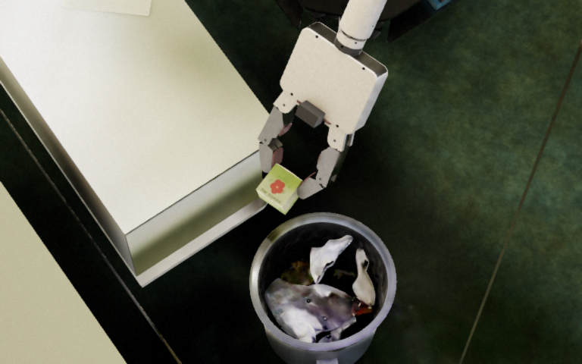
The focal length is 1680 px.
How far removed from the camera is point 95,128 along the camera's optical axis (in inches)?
117.63

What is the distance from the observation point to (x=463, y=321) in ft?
10.88

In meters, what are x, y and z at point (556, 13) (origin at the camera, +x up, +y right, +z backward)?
(0.357, 0.563, -3.557)

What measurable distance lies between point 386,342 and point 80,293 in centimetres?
61.5

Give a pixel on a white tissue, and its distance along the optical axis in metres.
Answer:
(330, 251), 3.128 metres

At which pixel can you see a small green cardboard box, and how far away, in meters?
[283,191], 2.849 meters

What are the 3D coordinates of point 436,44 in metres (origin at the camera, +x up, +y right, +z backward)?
(0.289, 0.305, -3.530)

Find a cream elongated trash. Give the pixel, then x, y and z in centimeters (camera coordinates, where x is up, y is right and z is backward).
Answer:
(362,263), at (-15.3, 13.4, -315.3)

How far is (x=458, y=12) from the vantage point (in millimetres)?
3556

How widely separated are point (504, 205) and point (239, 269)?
55.2cm

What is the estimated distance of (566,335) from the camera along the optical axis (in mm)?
3308

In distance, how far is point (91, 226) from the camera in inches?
133.26

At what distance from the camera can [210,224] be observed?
3.23 m

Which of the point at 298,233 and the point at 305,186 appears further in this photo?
the point at 298,233

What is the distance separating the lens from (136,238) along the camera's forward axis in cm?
303.9

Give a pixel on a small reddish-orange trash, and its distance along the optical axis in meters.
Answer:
[361,309], 3.176 meters

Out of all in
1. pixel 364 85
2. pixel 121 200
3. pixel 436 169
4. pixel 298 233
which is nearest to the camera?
pixel 364 85

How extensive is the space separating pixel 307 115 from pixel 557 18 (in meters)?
0.99

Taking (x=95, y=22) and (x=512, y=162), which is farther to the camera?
(x=512, y=162)

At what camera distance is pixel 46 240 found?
11.068ft

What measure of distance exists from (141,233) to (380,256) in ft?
1.46
